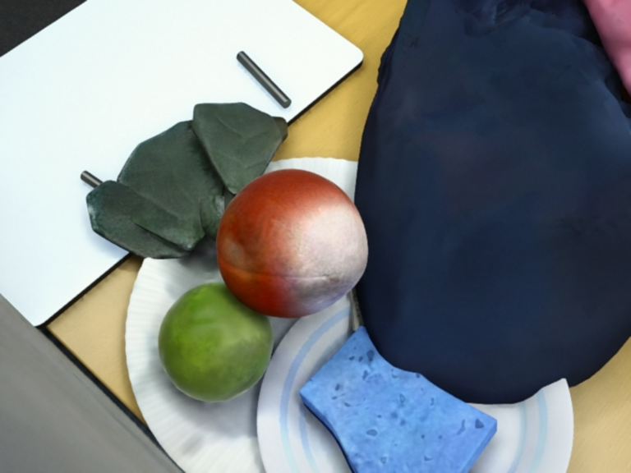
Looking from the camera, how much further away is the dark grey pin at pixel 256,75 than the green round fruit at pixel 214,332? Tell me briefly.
That's about 14.0 cm.
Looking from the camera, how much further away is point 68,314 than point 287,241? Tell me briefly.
That's about 9.2 cm.
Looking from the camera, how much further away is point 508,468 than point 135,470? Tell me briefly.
That's about 18.4 cm.
